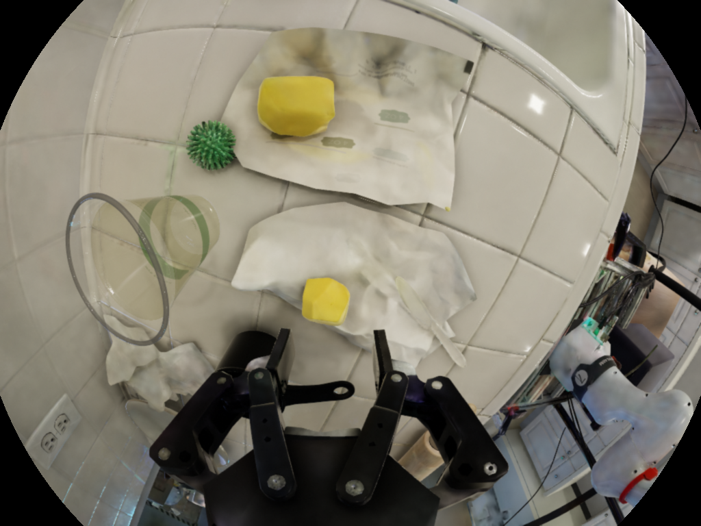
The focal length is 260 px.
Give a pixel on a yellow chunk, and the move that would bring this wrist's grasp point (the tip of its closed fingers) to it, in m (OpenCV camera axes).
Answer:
[333,302], offset (-0.001, -0.020, 0.023)

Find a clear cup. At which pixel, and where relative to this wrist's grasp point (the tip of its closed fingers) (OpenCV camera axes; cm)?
(122, 249), offset (-16.1, -5.8, -1.9)

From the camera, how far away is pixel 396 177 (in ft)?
0.581

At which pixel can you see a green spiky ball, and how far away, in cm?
(202, 149), 14.9 cm

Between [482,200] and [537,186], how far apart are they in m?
0.064

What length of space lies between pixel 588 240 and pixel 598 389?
14.70 inches

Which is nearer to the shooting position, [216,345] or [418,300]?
[418,300]

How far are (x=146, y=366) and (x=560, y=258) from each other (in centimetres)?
52.3

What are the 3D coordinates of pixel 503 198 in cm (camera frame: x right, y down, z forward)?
(13.4, -5.6, 19.3)

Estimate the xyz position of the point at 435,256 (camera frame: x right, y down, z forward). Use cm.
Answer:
(7.1, -0.5, 21.0)

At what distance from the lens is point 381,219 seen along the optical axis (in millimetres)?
197

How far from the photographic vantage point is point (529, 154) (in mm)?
177

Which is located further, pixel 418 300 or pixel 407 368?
pixel 418 300

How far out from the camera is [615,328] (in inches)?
18.12

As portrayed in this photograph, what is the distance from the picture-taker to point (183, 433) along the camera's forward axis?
2.88 inches

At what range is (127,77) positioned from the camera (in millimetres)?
137

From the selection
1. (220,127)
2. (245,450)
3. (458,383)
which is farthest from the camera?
(245,450)

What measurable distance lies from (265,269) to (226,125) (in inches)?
4.49

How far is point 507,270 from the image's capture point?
0.221 meters

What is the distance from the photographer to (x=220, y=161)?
168 mm
